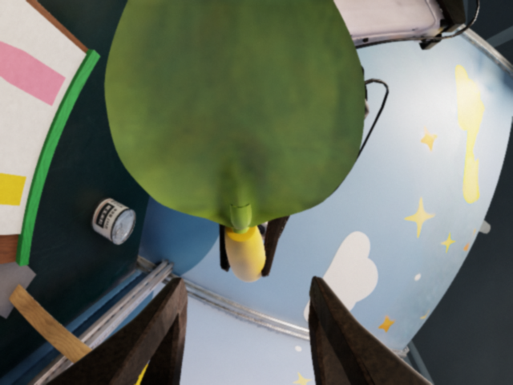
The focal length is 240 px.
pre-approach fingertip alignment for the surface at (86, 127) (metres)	left 0.250, up 0.021
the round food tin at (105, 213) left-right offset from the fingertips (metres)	left 0.266
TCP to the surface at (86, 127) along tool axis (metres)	0.238
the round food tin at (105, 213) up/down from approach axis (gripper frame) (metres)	down 0.136
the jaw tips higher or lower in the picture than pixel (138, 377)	higher
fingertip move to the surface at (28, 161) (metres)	left 0.194, up 0.038, forward 0.073
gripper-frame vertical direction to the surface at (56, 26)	up
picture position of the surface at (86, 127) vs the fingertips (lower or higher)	higher
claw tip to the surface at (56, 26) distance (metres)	0.237
